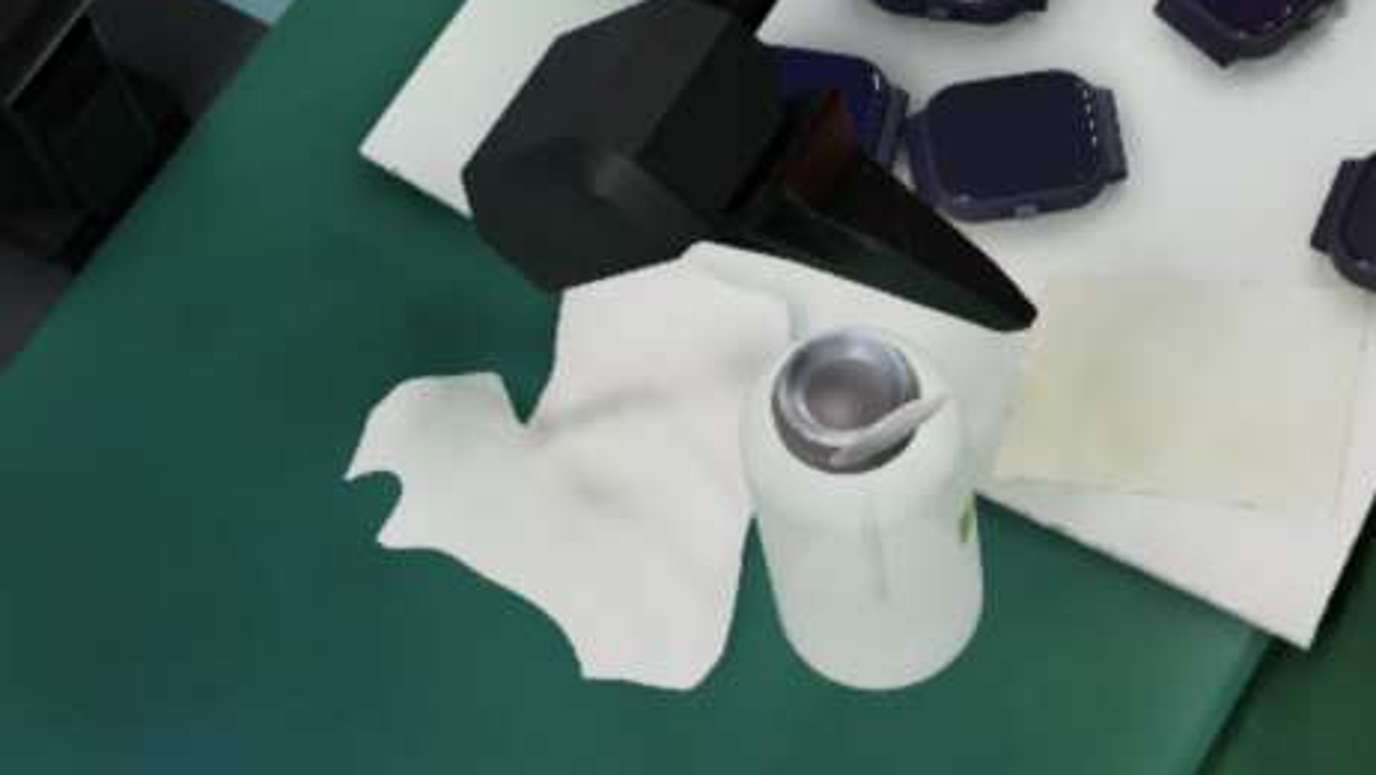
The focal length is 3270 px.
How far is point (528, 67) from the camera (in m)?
0.973
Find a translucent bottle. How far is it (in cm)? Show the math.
Position in the image: (856, 612)
Opposite edges: (756, 521), (973, 492)
Size in pixels = sqrt((973 - 756)^2 + (521 - 492)^2) = 219 px
Physical size ≈ 5.4 cm
Depth = focal length * physical size / size in pixels = 3270 * 5.4 / 219 = 80.6 cm
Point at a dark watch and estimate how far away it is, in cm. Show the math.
Position in the image: (960, 153)
Opposite edges: (908, 164), (1119, 131)
Size in pixels = sqrt((1119 - 908)^2 + (164 - 131)^2) = 214 px
Physical size ≈ 6.1 cm
Depth = focal length * physical size / size in pixels = 3270 * 6.1 / 214 = 93.2 cm
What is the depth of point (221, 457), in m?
0.923
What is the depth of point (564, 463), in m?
0.912
